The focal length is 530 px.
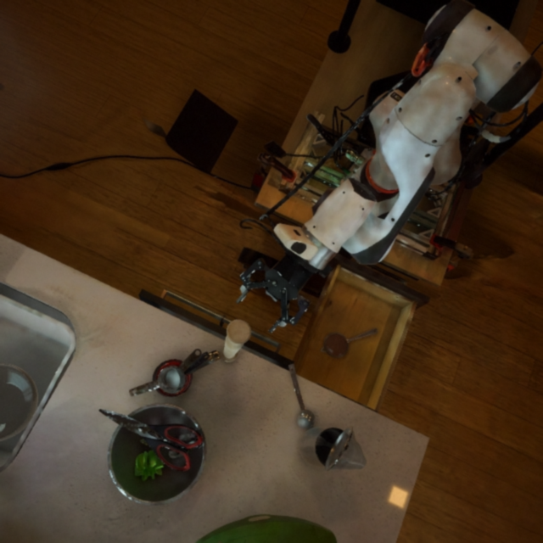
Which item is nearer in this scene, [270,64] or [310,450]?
[310,450]

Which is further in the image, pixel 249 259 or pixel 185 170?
pixel 185 170

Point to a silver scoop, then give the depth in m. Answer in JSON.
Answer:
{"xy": [309, 418], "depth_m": 1.213}

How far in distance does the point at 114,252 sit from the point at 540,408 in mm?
1930

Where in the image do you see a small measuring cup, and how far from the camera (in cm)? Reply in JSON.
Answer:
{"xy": [170, 381], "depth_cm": 118.1}

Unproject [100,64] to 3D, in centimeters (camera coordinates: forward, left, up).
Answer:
(245.2, 78.8, 95.6)

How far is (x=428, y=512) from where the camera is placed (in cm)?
210.0

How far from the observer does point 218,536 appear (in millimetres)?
938

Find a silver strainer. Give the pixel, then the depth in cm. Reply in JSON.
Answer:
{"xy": [342, 460], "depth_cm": 99.5}

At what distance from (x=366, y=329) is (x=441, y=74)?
921 millimetres

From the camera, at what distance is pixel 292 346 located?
7.246ft

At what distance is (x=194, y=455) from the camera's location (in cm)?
114.8

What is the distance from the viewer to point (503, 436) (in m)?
2.23

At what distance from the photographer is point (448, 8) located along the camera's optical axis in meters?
0.89

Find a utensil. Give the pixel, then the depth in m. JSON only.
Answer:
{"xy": [129, 424], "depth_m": 1.094}

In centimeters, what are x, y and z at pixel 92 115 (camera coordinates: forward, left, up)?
(237.2, 79.6, 69.4)

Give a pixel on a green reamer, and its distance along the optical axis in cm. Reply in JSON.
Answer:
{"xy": [149, 464], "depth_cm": 111.2}

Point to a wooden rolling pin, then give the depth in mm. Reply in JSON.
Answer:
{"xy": [238, 327], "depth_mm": 987}

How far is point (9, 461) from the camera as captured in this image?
1.14 metres

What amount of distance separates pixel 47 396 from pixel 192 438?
0.35 m

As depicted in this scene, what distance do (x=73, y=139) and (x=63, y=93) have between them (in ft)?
0.77

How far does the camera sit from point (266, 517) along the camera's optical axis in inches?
38.44
